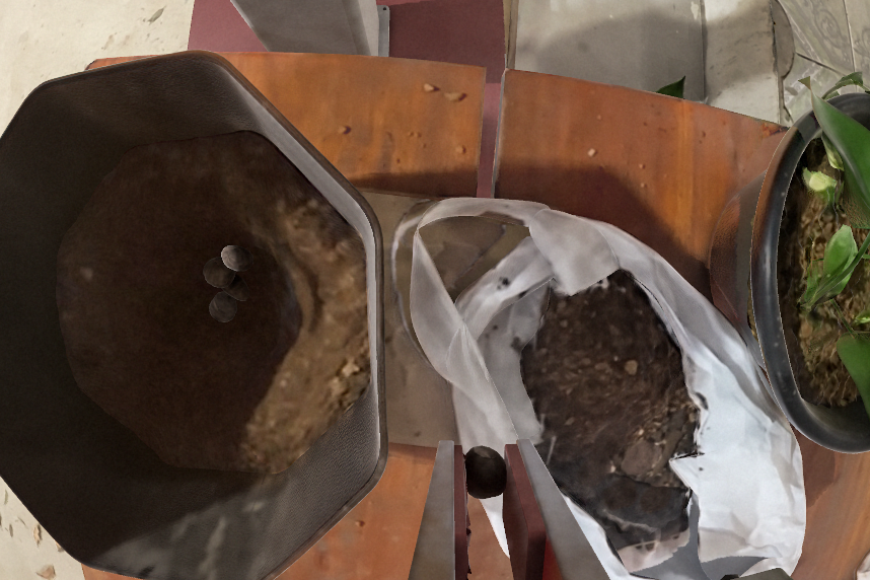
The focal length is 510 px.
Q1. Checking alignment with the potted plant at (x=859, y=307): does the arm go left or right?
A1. Right.

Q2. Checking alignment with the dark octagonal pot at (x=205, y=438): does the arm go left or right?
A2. Left.

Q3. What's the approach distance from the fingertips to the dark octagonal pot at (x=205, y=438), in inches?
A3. 3.5 inches.

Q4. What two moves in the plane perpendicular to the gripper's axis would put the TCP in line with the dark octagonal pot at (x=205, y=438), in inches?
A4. 4.9 inches to the left, then 1.2 inches down.

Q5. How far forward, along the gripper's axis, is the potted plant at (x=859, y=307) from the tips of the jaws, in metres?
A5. 0.120 metres.

